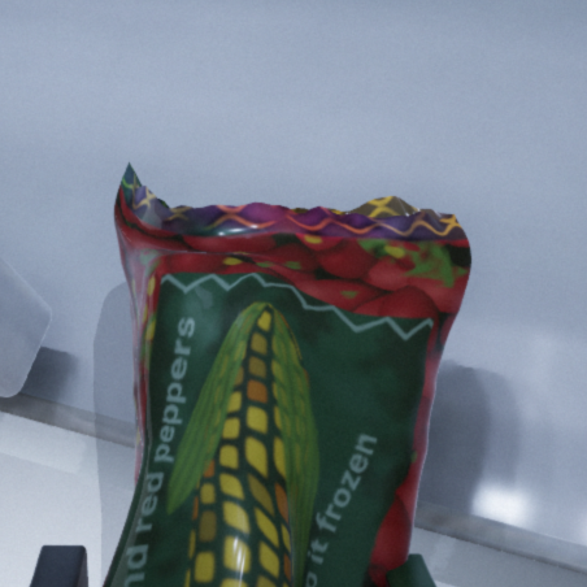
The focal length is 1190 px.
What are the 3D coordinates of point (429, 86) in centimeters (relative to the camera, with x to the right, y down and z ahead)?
(3.3, -5.0, 29.7)

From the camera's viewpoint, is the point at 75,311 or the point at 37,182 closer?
the point at 75,311

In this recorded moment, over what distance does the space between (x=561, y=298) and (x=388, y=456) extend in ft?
0.305

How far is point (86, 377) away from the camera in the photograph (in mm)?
284

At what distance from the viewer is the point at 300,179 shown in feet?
0.965

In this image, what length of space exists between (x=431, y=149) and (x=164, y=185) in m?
0.068

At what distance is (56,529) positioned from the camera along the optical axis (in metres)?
0.486

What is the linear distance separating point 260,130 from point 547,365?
0.097m

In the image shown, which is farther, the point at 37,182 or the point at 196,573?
the point at 37,182

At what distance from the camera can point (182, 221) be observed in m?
0.208

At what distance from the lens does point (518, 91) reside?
290mm

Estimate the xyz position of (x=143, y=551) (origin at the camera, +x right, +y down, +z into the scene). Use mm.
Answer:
(-22, 37, 170)

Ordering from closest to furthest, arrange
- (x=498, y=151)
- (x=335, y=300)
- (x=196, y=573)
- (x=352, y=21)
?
(x=196, y=573) → (x=335, y=300) → (x=498, y=151) → (x=352, y=21)

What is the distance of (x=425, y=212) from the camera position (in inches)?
8.51

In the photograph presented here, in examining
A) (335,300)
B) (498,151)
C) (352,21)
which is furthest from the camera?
(352,21)

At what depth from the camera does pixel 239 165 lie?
11.84 inches

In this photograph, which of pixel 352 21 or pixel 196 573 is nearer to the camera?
pixel 196 573

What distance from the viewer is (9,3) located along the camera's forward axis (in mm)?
347

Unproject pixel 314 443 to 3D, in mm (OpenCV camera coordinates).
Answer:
(3, 23, 179)

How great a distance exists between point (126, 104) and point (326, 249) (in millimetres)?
132

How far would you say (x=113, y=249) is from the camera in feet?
0.980
